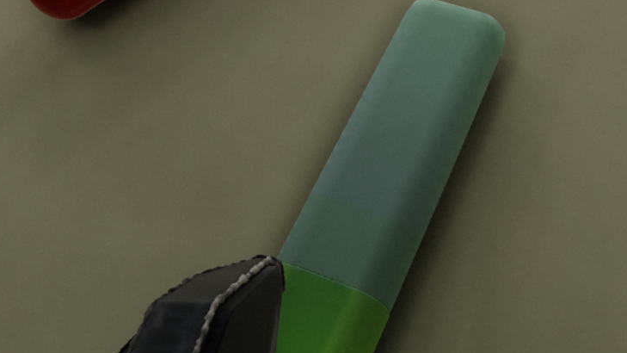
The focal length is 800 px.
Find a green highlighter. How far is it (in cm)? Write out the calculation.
Position in the image: (440, 58)
Endpoints: (348, 121), (452, 170)
Span in the image = √((452 − 348)² + (170 − 121)²) = 115 px
Physical span ≈ 2.5 cm
Distance from the camera = focal length × physical span ÷ span in the image = 800 × 2.5 ÷ 115 = 17.4 cm
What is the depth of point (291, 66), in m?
0.200
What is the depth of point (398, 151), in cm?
17.0
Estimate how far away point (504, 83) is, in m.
0.193
